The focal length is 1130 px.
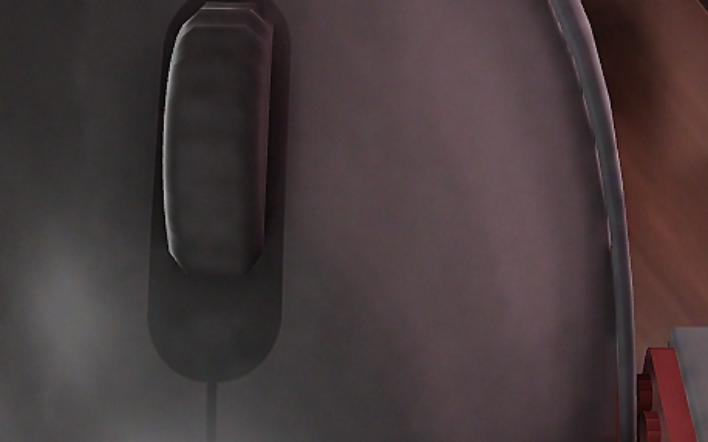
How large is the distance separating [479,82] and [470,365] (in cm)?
1.9

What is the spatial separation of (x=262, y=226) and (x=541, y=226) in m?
0.019

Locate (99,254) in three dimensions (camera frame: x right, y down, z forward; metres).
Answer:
(-0.016, 0.002, 0.073)

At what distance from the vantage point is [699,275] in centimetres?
14.0

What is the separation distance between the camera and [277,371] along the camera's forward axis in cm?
7.2

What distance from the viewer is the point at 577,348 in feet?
0.253

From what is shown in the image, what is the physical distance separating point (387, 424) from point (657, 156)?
7.6cm

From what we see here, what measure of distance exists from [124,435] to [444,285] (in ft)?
0.073

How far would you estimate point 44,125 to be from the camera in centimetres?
7.6

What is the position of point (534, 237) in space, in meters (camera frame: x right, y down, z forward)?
(0.012, 0.001, 0.076)

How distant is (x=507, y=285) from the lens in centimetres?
7.4

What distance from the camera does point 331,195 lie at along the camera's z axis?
74mm

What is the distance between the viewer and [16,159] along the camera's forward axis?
0.248 feet

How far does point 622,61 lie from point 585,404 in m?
0.066

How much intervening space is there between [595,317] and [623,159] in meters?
0.062

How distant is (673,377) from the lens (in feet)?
0.282

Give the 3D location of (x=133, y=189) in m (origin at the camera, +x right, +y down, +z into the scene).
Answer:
(-0.014, -0.002, 0.074)

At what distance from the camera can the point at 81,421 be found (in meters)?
0.073
